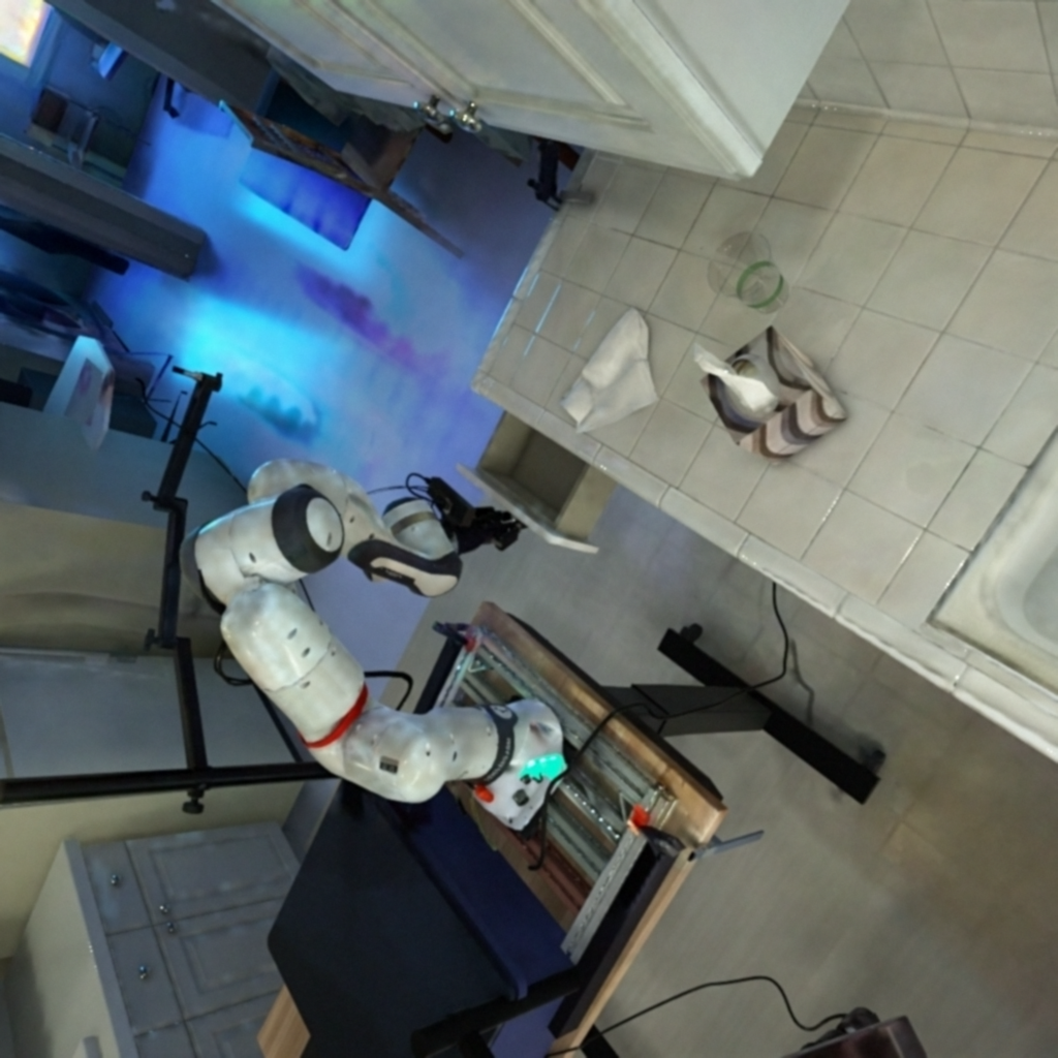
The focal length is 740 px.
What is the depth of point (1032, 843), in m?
1.505
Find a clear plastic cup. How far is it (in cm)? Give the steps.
Pixel: (763, 279)
Opposite edges: (727, 238), (762, 313)
Span in the image = √((762 - 727)² + (313 - 238)²) = 83 px
True span ≈ 12.2 cm
Depth = focal length · true span / span in the image = 740 · 12.2 / 83 = 108.8 cm
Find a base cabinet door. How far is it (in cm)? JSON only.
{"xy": [174, 905], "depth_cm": 247.9}
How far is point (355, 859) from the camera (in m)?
1.289
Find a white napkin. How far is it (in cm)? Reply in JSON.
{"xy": [631, 386], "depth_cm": 122.0}
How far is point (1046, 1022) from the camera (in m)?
1.444
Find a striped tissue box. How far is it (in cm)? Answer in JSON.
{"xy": [774, 442], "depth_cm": 97.2}
